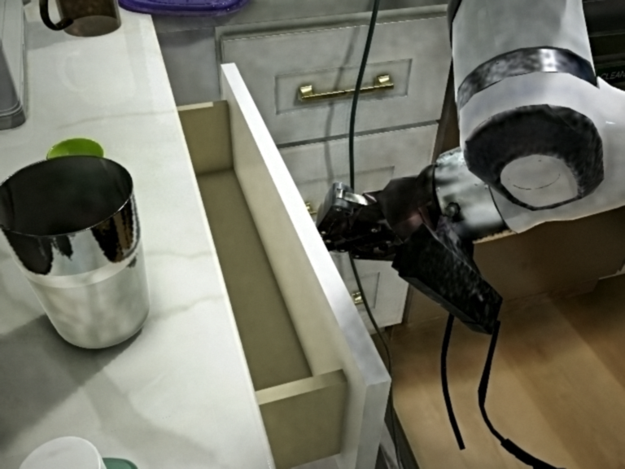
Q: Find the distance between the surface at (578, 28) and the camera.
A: 39.9 cm.
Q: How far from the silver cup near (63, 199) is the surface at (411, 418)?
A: 117.2 cm.
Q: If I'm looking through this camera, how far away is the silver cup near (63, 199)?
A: 33.4 cm.
